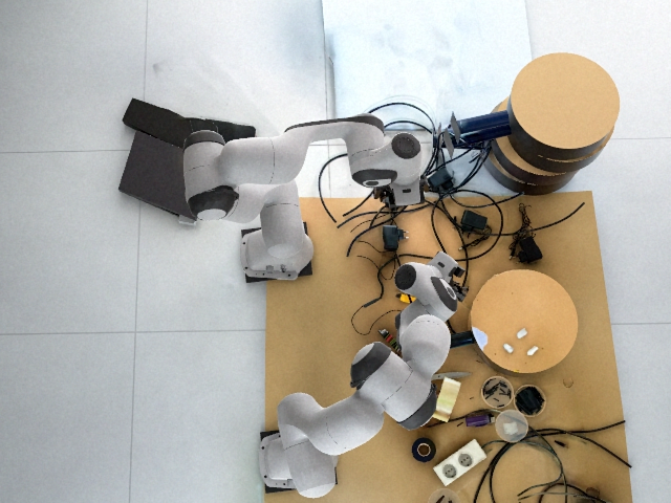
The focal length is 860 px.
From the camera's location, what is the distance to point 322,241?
2.644 m

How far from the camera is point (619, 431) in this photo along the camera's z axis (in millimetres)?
2439

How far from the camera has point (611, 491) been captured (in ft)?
7.833

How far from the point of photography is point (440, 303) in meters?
2.215

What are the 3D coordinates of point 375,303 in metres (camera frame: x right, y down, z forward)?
(0.121, 0.156, 2.578)

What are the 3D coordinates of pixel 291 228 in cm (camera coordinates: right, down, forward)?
(-11.4, -5.9, 225.1)

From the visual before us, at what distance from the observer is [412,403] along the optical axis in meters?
1.887

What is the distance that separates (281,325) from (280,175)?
707 mm

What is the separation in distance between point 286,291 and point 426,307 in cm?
53.1

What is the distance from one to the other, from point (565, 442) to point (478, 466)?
0.257 meters

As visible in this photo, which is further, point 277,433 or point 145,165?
point 145,165

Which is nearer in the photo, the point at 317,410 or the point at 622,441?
the point at 317,410

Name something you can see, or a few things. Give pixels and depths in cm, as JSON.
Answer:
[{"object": "black cable", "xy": [585, 495], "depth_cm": 237.8}, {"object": "large round disc", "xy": [520, 302], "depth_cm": 248.4}, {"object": "black power adapter", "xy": [388, 231], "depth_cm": 261.7}, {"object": "white power strip", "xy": [451, 474], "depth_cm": 239.2}]

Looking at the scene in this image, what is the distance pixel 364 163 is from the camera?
2057mm

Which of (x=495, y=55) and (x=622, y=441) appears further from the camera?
(x=495, y=55)

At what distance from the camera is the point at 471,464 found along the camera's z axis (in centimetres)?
238.1

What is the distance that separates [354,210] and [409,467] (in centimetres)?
79.2

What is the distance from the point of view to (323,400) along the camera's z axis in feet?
8.172
